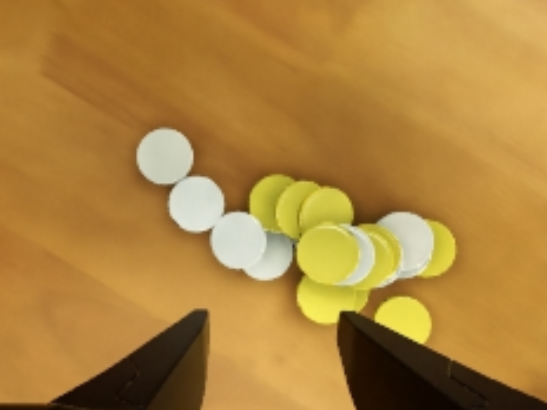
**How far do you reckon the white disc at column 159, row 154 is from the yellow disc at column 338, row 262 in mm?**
103 mm

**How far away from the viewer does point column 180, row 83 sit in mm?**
195 mm

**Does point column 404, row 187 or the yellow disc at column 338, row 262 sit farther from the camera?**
point column 404, row 187

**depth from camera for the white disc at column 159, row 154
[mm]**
188 mm

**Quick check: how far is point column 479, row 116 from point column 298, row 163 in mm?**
94 mm

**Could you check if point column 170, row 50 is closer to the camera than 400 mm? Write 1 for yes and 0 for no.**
1

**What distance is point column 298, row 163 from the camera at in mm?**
197 mm

